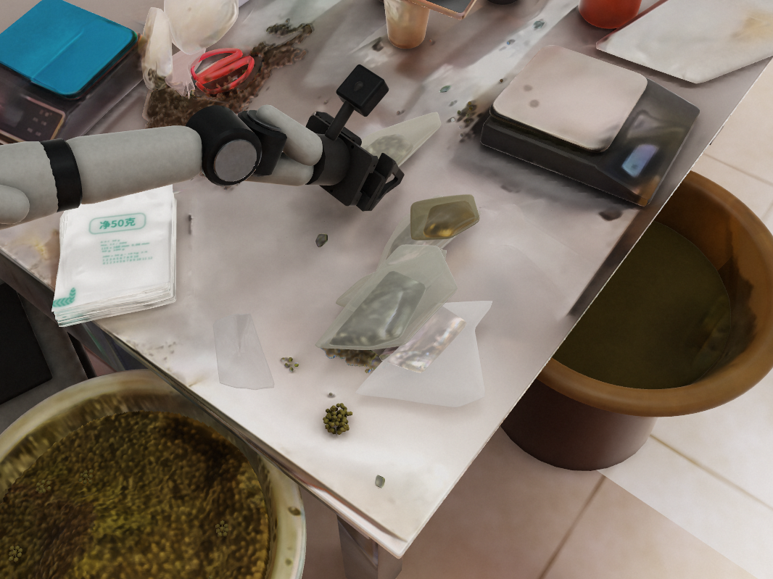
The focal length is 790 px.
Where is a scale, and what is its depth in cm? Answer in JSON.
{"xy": [673, 121], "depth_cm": 97.5}
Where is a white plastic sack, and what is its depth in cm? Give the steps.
Position in the image: (208, 26)
Endpoints: (148, 14), (205, 48)
Span in the image = sqrt((205 - 148)^2 + (48 - 14)^2) = 66 px
Physical span ≈ 9.1 cm
Depth = focal length * physical span / span in the image = 790 * 9.1 / 66 = 108.9 cm
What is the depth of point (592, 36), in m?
1.10
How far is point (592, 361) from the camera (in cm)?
98.2
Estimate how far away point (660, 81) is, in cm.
104.4
